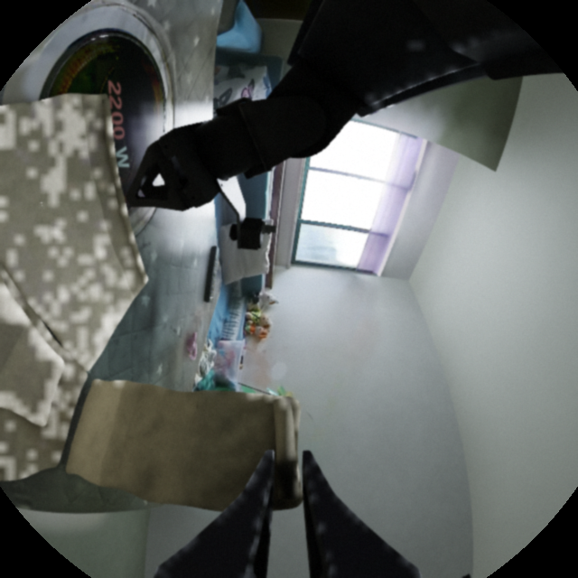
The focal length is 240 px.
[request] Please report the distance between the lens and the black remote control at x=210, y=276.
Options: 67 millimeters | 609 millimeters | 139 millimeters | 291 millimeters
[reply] 609 millimeters
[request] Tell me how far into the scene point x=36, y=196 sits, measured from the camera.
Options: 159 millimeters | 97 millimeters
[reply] 97 millimeters
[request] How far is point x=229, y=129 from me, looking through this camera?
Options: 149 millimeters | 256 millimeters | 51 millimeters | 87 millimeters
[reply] 149 millimeters
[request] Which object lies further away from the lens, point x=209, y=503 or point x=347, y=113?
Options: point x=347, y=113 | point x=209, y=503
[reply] point x=347, y=113
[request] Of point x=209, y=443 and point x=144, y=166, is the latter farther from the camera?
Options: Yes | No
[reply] Yes
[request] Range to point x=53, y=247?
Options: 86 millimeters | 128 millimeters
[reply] 128 millimeters
